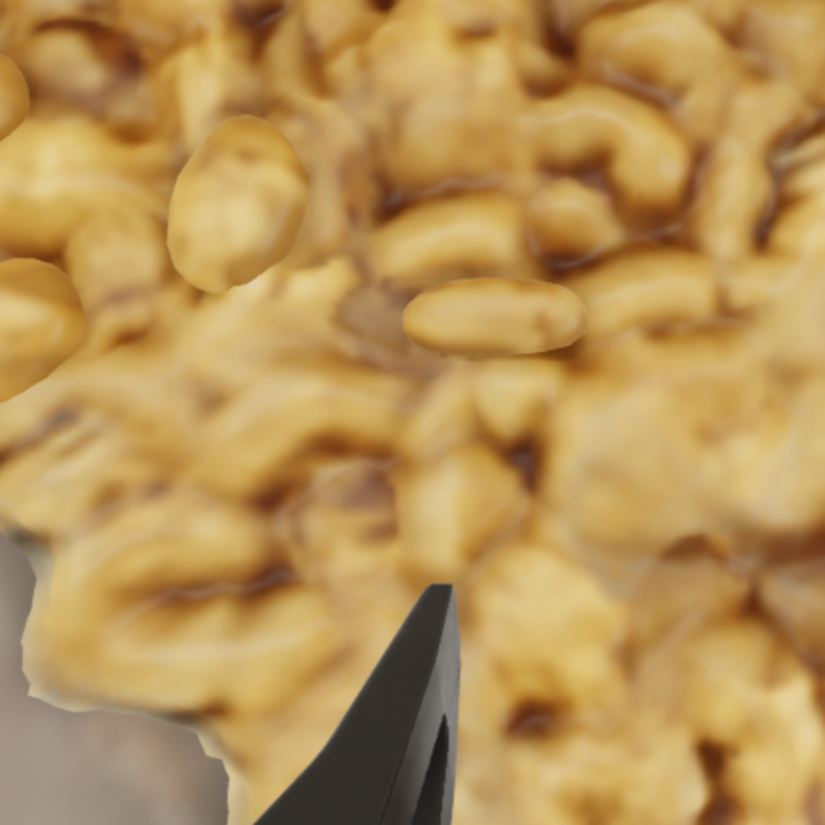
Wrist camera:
<question>The fried snack at 441,322 less wide than 2.8 centimetres?</question>
<answer>yes</answer>
<question>From the image, estimate how long the fried snack at 441,322 really is. In cm, please. Roughly is fine. Say it as you would aloud.</question>
<answer>four centimetres</answer>
